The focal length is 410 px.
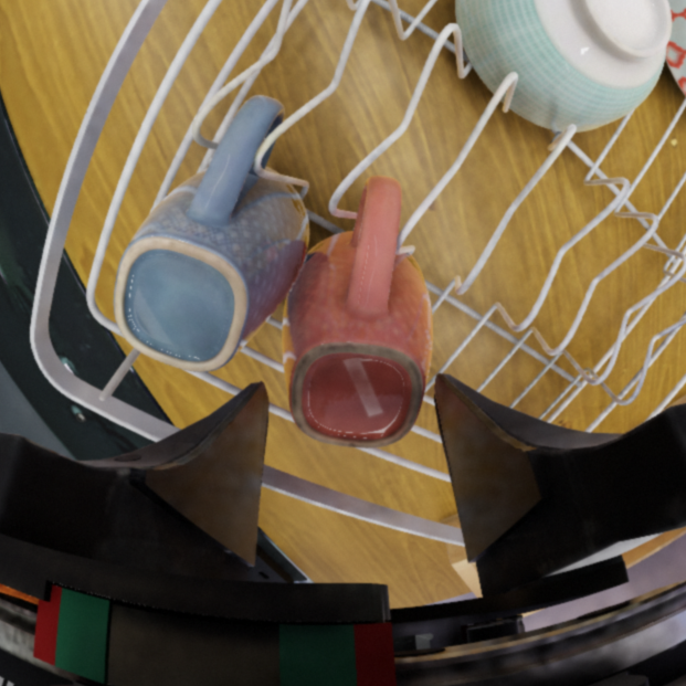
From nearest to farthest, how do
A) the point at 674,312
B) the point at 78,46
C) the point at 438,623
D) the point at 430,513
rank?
the point at 438,623 → the point at 78,46 → the point at 674,312 → the point at 430,513

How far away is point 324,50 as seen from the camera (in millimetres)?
171

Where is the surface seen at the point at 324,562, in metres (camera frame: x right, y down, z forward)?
(-0.022, 0.232, 0.388)

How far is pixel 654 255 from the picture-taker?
22.9 centimetres

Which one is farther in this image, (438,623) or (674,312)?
(674,312)

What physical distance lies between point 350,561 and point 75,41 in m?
0.493

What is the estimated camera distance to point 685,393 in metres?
0.299

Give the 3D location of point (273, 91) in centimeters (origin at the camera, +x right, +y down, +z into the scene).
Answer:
(-3.8, -12.9, 18.1)

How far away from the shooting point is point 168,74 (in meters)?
0.106

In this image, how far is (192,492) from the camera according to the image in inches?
2.96

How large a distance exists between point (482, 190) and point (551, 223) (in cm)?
5.2

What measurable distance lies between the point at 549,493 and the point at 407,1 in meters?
0.224

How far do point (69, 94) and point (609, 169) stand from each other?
333 millimetres

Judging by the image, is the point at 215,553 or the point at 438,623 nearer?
the point at 438,623

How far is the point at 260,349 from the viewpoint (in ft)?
0.843

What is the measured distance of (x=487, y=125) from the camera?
0.191 meters

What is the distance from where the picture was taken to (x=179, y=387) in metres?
0.270

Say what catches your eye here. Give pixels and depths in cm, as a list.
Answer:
- white wire dish rack (556, 143): 15.0 cm
- light green bowl (569, 37): 10.7 cm
- blue-grey mug (208, 275): 11.1 cm
- orange-red mug (379, 301): 13.1 cm
